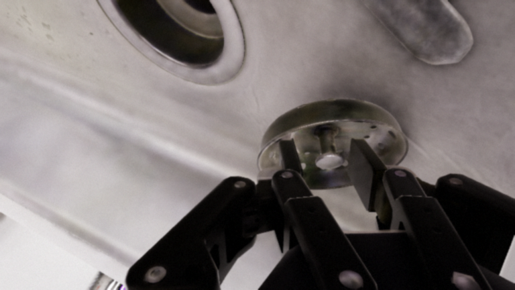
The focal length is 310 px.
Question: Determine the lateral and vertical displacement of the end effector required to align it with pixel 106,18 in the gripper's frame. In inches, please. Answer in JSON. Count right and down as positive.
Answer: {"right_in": -5.7, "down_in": -2.6}

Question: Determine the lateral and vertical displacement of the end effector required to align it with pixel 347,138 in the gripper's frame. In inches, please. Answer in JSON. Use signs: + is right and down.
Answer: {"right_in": 0.7, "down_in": -0.1}

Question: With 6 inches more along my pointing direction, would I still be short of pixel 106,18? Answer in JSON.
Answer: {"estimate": false}

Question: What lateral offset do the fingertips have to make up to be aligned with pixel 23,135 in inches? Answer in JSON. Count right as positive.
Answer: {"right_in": -10.4}

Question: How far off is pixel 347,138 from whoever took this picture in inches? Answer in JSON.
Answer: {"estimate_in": 7.3}

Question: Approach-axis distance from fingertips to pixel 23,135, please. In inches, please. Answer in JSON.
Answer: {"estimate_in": 5.1}

